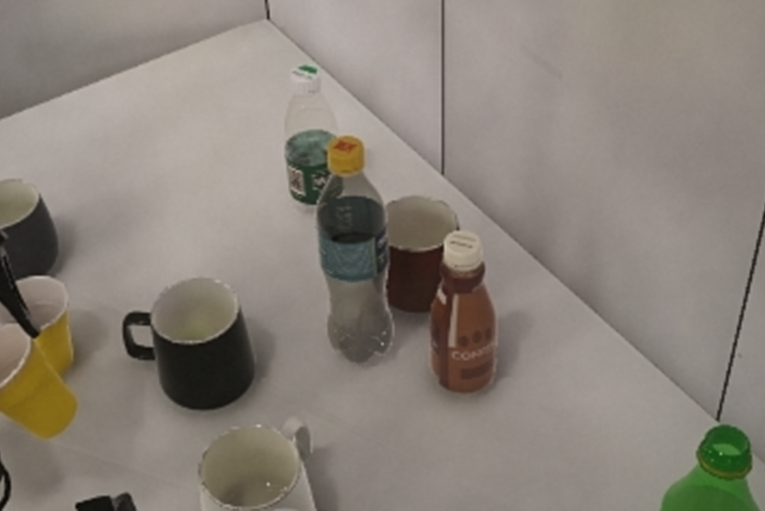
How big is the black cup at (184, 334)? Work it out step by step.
Real size ≈ 11.8 cm
Edge pixels: (169, 287), (210, 409)
Size in the image = √((210 - 169)² + (409 - 287)²) = 129 px
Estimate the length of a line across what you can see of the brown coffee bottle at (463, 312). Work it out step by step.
Real size ≈ 5.5 cm
Edge pixels: (431, 312), (495, 312)
Size in the image = 495 - 431 = 64 px
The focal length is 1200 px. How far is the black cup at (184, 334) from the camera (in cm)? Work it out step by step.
Depth = focal length · real size / size in the image = 1200 · 11.8 / 129 = 109.8 cm
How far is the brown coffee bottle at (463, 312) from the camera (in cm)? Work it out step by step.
Depth = focal length · real size / size in the image = 1200 · 5.5 / 64 = 103.1 cm
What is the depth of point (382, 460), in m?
1.043
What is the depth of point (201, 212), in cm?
132.5
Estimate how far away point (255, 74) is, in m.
1.516
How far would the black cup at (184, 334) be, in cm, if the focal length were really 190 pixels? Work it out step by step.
Depth = focal length · real size / size in the image = 190 · 11.8 / 129 = 17.4 cm
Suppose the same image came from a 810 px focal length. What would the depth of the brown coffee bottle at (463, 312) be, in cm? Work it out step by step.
Depth = focal length · real size / size in the image = 810 · 5.5 / 64 = 69.6 cm
